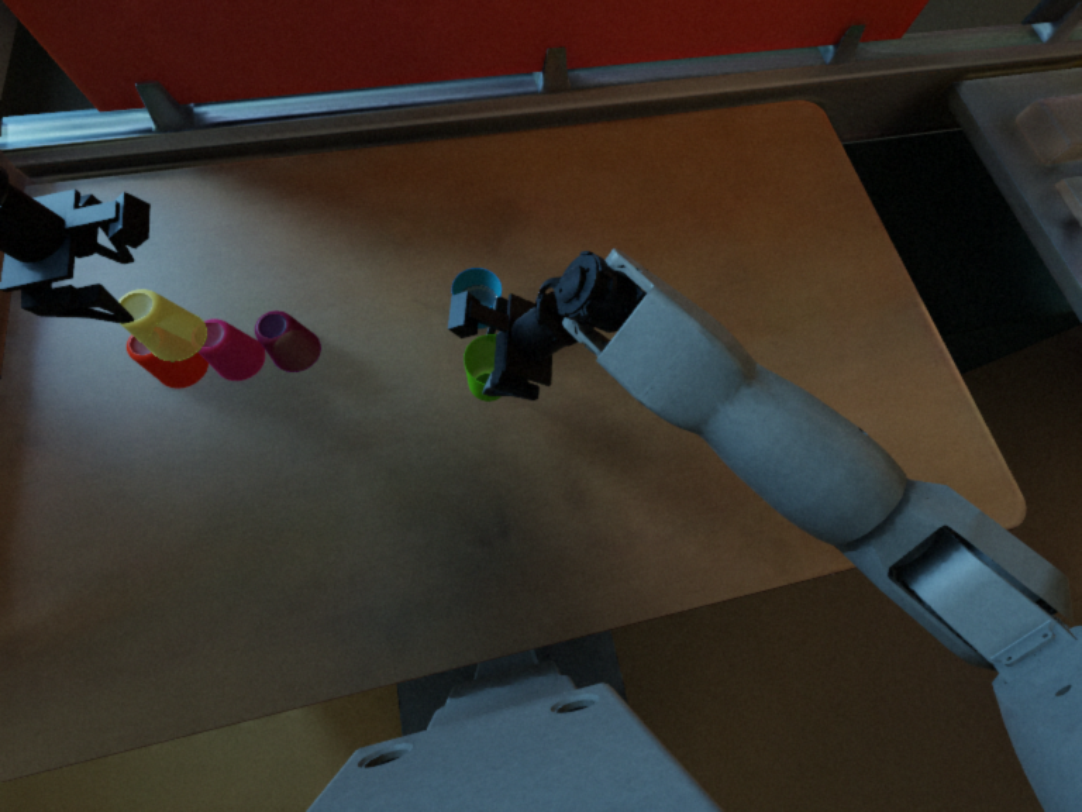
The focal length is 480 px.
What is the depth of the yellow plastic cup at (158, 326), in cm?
64.3
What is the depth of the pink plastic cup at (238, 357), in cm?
69.6
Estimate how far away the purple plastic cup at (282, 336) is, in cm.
69.0
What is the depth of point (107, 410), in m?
0.727
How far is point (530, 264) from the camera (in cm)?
86.0
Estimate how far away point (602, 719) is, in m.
0.270
